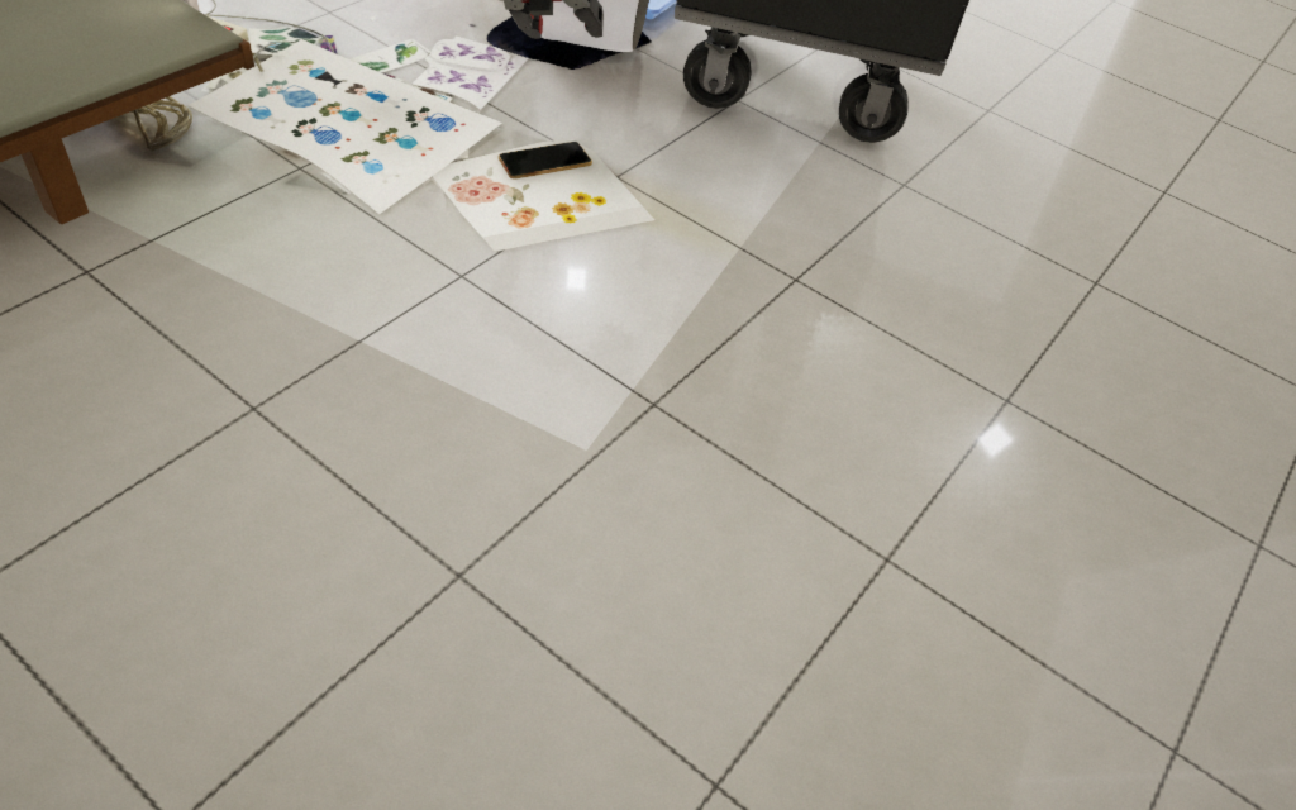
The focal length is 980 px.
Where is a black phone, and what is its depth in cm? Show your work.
Location: (518, 165)
Endpoints: (503, 167), (587, 153)
Size in the image = sqrt((587 - 503)^2 + (167 - 153)^2) = 85 px
True size: about 16.9 cm
Depth = focal length * true size / size in the image = 980 * 16.9 / 85 = 194.8 cm
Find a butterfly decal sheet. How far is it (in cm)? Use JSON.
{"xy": [466, 82], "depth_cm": 204.3}
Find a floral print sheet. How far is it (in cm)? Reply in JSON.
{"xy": [501, 218], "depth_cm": 176.1}
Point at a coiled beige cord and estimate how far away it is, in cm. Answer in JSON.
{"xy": [162, 132], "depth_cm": 179.4}
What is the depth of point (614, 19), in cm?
205.7
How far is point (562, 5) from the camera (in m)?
2.050
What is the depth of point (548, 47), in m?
2.165
